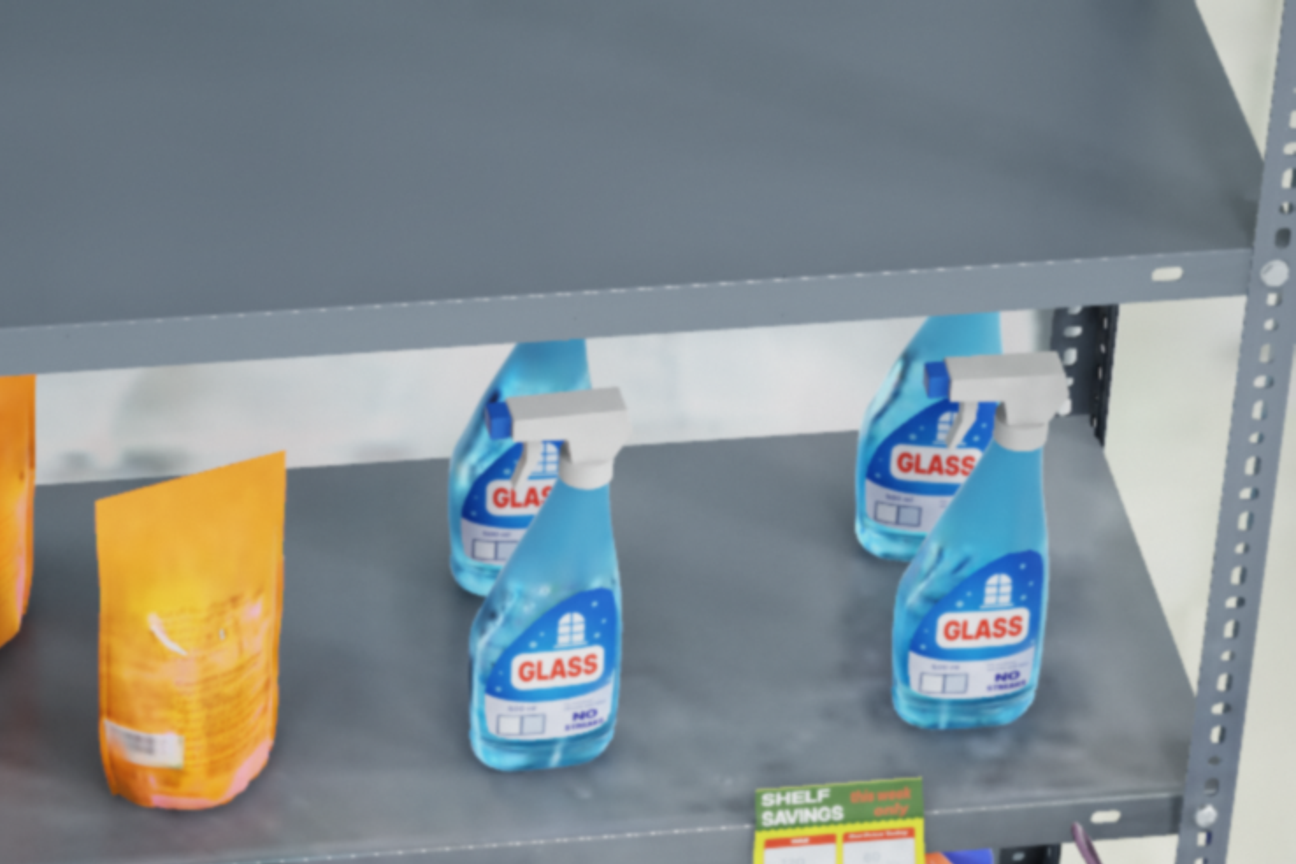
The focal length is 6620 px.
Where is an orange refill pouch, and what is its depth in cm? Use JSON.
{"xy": [167, 654], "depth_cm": 378.1}
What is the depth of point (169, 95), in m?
3.731
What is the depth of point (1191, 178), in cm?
368.6
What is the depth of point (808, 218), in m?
3.648
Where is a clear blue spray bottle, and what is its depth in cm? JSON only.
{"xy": [984, 548], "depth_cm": 383.5}
